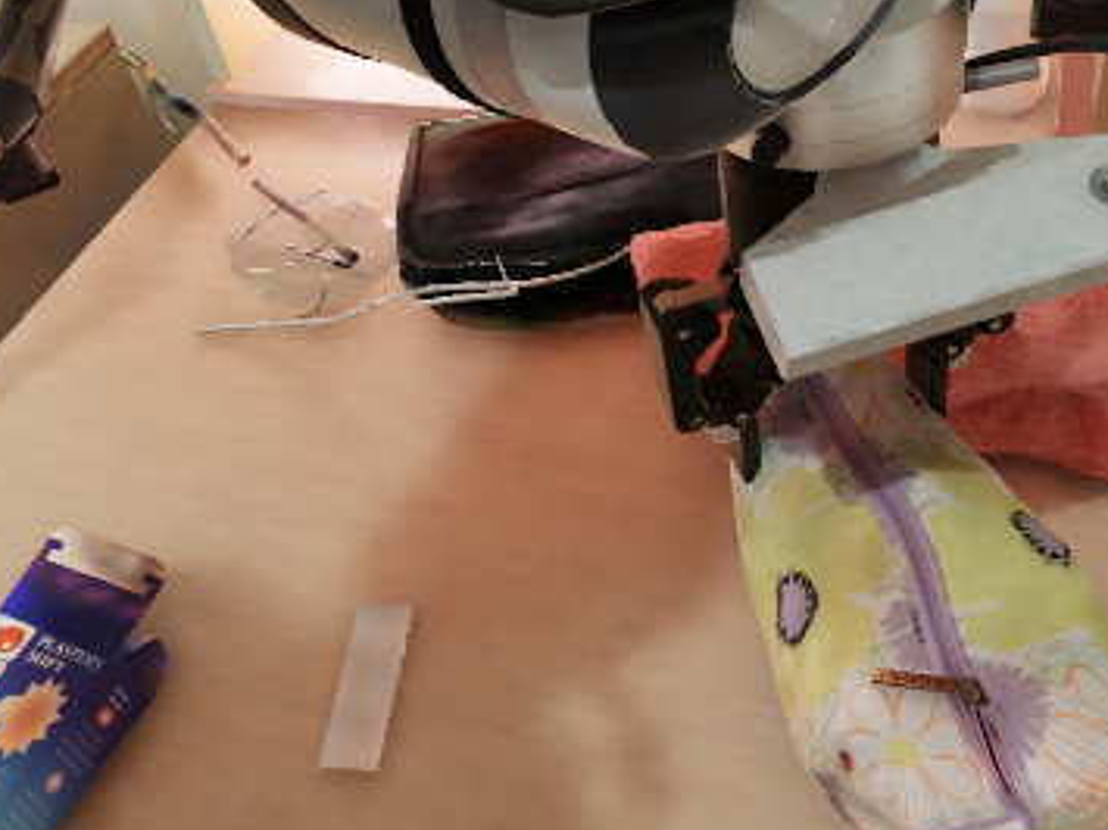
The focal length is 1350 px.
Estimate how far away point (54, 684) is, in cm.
61.4
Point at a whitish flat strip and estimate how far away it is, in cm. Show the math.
Pixel: (372, 638)
Opposite edges: (347, 770), (388, 605)
Size in the image = sqrt((388 - 347)^2 + (770 - 605)^2) = 170 px
True size: about 8.2 cm
Depth = focal length * true size / size in the image = 1350 * 8.2 / 170 = 65.1 cm
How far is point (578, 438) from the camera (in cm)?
70.7
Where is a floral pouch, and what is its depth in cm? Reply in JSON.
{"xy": [925, 744], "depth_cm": 43.7}
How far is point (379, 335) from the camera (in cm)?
79.8
